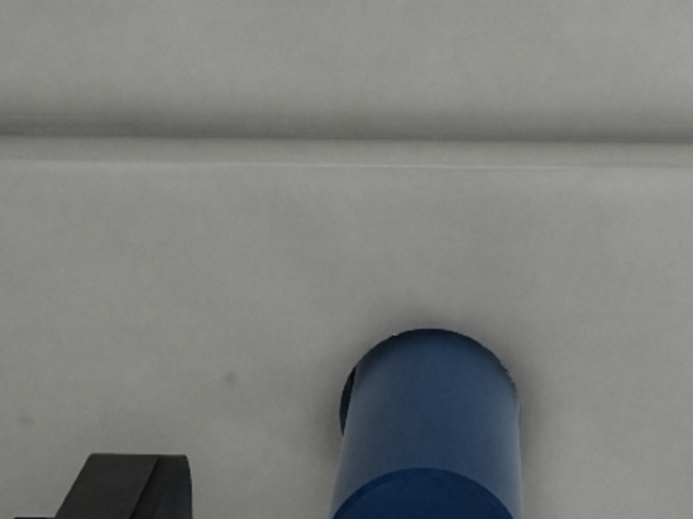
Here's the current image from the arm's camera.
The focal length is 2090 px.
Q1. How long would a straight line from the spot at pixel (x=164, y=351) to the blue peg at (x=415, y=452) be? A rough figure will do.
A1. 4 cm

Q2. How long would a straight line from the spot at pixel (x=422, y=442) to the spot at pixel (x=278, y=493) be? A rough figure will do.
A2. 4 cm

Q3. How long would a straight line from the spot at pixel (x=275, y=273) to the spot at pixel (x=530, y=27) be? A rough figure will do.
A3. 3 cm

Q4. How long would a straight line from the spot at pixel (x=558, y=220) to the spot at pixel (x=184, y=139) be? A rough figure will do.
A4. 4 cm

Q5. Which of the spot at pixel (x=164, y=351) and the blue peg at (x=415, y=452) is the camera farther from?
A5. the spot at pixel (x=164, y=351)

Q6. Is the spot at pixel (x=558, y=220) nearer than 30 cm to the camera or not? Return a boolean.
A6. true

